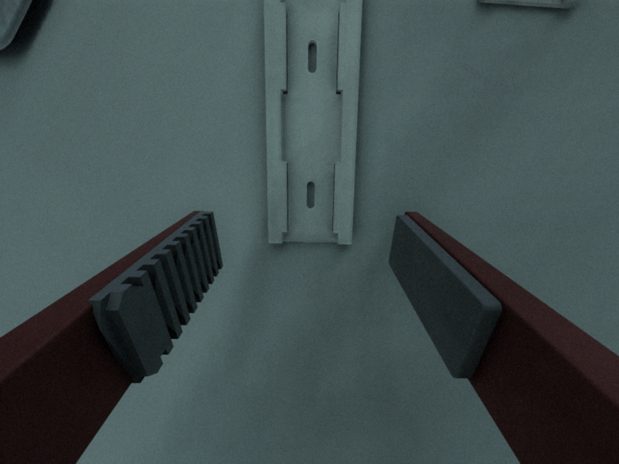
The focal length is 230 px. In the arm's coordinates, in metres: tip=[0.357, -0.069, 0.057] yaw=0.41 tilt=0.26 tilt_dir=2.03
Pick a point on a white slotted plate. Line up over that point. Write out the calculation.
White slotted plate: at (308, 147)
Where the gripper would land: (307, 223)
Error right in the image ≈ 0.000 m
Error up in the image ≈ 0.036 m
Image right, in the arm's axes = (cos(yaw), sin(yaw)) = (cos(0.41), sin(0.41)) = (0.917, 0.399)
Image up, in the arm's axes = (-sin(yaw), cos(yaw)) = (-0.399, 0.917)
Move = error right * image right + error up * image up = 0.000 * (0.917, 0.399) + 0.036 * (-0.399, 0.917) = (-0.014, 0.033) m
Goal = tip + move = (0.357, -0.069) + (-0.014, 0.033) = (0.343, -0.036) m
Distance to move = sqrt((-0.014)^2 + 0.033^2) = 0.036 m
Already lined up (within 0.02 m)? 0.036 >= 0.02, so no
